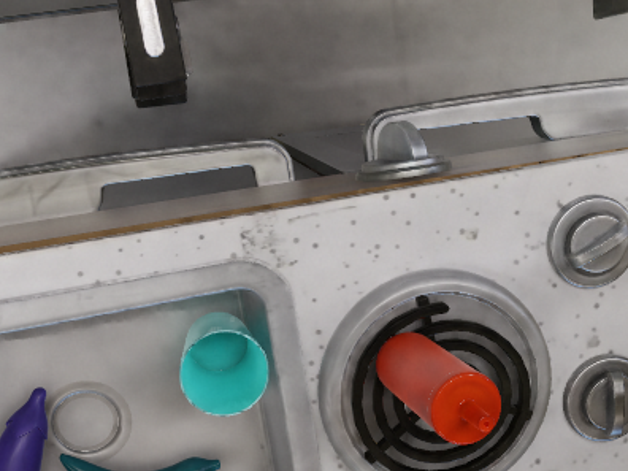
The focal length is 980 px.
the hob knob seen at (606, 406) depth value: 55.0 cm
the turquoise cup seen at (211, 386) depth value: 56.9 cm
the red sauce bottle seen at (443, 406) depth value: 43.3 cm
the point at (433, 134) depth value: 83.7 cm
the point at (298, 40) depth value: 106.1 cm
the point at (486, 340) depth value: 53.9 cm
